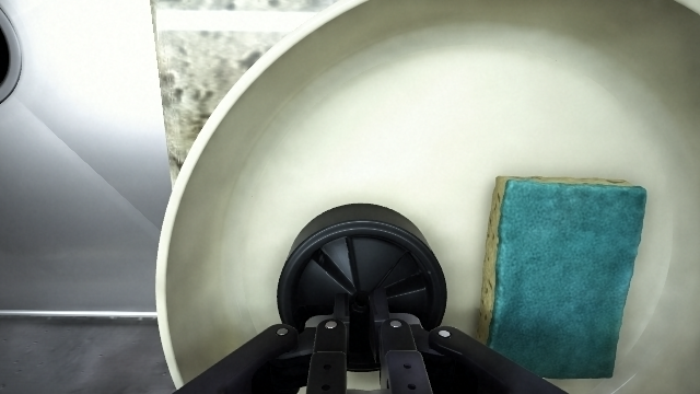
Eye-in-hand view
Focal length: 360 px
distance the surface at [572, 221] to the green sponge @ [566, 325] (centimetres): 5.9
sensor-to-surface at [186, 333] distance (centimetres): 17.1
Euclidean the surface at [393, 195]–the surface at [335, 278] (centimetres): 5.4
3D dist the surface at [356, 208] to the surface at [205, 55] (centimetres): 10.8
